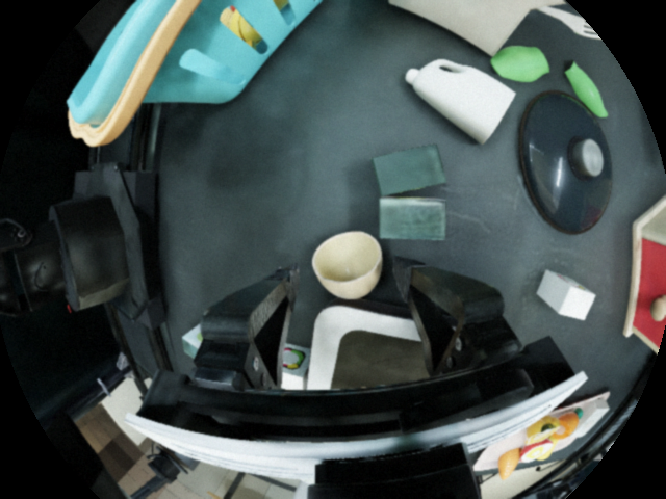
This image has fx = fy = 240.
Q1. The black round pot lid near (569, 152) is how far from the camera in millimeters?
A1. 96

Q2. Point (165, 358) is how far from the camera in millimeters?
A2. 280

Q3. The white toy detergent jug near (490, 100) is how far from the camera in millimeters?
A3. 95

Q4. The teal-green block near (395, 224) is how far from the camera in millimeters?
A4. 121

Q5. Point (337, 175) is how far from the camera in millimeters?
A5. 159

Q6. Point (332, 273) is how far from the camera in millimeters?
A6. 167

